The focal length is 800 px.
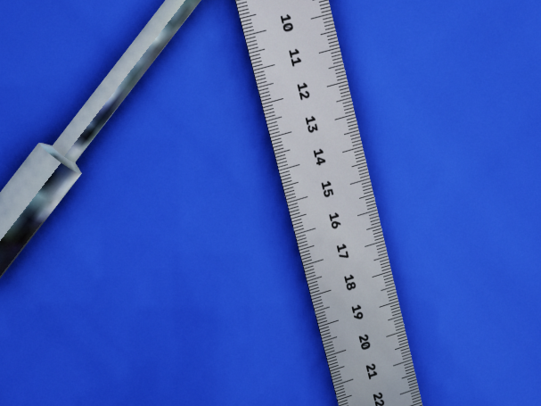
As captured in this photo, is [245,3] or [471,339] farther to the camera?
[471,339]

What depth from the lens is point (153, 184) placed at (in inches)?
9.53

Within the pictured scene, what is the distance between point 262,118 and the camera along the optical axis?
0.243 m

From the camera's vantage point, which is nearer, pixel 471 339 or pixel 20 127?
pixel 20 127

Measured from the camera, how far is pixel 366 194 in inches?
9.58

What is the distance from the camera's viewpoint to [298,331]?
252 mm

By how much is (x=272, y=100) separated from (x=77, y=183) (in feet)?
0.207

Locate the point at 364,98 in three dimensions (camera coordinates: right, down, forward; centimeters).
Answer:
(2.9, -3.2, 24.5)

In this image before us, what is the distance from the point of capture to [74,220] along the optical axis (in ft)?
0.791

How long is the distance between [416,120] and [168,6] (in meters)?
0.082

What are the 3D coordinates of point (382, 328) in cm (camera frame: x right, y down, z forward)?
(3.5, 3.9, 25.1)

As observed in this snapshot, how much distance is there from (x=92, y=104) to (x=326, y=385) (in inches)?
4.46

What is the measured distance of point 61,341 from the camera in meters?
0.246

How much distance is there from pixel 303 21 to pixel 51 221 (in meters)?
0.095

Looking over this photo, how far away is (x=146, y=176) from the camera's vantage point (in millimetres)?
242

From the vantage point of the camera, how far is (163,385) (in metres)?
0.250

